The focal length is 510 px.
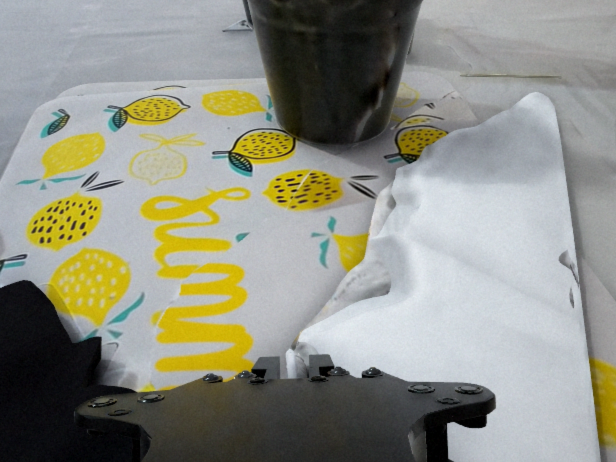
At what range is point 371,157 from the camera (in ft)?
1.017

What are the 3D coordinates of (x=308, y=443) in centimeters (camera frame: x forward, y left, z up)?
(8.3, 0.0, -3.5)

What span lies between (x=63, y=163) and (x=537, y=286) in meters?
0.268

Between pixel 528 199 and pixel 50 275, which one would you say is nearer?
pixel 50 275

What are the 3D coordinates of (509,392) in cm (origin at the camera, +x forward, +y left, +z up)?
(18.0, -7.1, -5.7)

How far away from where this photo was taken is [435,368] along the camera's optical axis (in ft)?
0.603

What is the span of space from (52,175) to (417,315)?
0.224 metres

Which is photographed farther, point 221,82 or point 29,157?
point 221,82

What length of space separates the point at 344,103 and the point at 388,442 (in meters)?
0.236

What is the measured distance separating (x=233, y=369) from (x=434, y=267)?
9.5 centimetres

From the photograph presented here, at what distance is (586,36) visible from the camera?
0.459 m

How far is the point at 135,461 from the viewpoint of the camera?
12.2 centimetres

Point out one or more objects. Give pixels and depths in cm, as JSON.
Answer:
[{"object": "lemon placemat", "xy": [103, 87], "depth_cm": 38.1}]

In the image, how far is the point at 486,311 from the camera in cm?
20.5

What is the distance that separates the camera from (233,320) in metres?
0.219

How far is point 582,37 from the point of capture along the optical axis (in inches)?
18.01

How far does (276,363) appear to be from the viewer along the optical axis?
16.7cm

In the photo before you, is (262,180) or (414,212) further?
(262,180)
